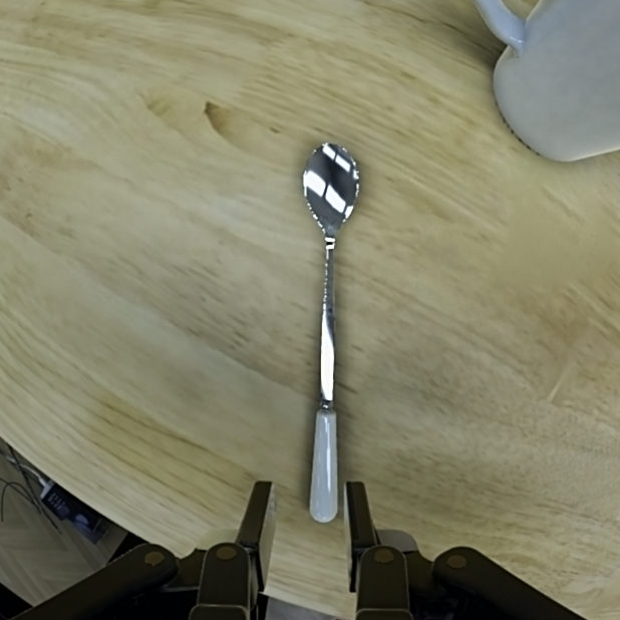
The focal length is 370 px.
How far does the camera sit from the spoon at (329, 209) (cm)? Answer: approximately 15.7 cm
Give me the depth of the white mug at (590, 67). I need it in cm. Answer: approximately 7.8 cm
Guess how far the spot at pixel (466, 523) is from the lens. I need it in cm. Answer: approximately 17.7 cm
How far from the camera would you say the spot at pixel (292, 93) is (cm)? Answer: approximately 15.3 cm
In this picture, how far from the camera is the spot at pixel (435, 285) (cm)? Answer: approximately 16.1 cm
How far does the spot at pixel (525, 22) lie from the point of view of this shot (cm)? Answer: approximately 10.5 cm
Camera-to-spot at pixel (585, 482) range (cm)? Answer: approximately 17.2 cm
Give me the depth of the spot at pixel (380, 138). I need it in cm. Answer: approximately 15.4 cm
